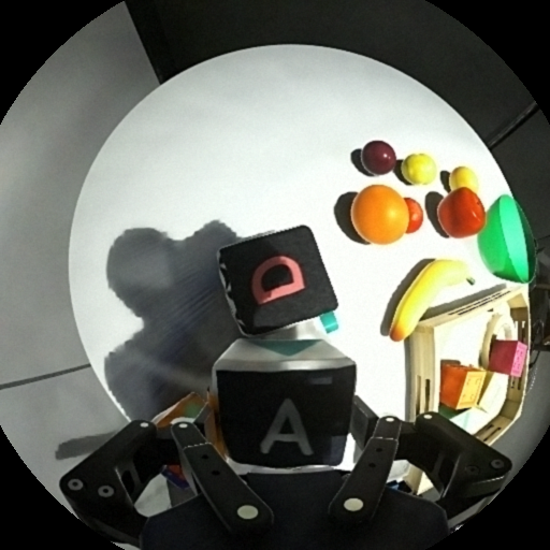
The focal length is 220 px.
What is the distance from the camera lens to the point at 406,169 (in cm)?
24.4

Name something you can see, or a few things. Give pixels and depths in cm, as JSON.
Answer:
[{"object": "orange fruit", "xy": [373, 207], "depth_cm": 19.4}, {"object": "large red apple", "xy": [459, 210], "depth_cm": 20.2}, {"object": "green bowl", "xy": [497, 239], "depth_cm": 18.7}, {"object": "yellow banana", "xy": [407, 310], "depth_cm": 20.9}, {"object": "dark purple plum", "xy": [372, 156], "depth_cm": 23.1}]

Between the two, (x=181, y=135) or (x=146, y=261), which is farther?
(x=181, y=135)

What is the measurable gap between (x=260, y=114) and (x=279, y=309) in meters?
0.314

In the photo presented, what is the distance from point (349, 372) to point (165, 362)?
0.724 feet

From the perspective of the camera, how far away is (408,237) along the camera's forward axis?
0.839 ft

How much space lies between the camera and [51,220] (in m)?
0.280

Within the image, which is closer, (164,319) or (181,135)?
(164,319)

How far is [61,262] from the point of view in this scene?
1.091ft

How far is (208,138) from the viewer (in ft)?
0.899

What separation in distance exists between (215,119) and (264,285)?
0.301 meters

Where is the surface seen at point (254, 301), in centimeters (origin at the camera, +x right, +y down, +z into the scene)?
(-1.5, 1.9, 15.9)

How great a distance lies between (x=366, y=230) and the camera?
21.0 centimetres

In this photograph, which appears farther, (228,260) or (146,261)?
(146,261)

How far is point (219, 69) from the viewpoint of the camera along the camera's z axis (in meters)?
0.310

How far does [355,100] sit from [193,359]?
0.503 metres

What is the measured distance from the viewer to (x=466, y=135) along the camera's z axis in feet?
1.005

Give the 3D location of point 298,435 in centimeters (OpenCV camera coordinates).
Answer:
(1.3, 8.7, 9.4)
